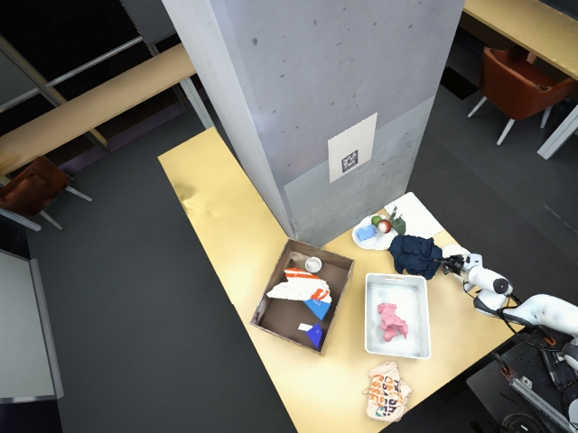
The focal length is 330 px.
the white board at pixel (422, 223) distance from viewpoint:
1.92 metres
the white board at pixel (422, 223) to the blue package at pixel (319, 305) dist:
0.82 metres
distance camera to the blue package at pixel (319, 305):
1.57 metres
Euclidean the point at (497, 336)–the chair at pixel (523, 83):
1.72 metres
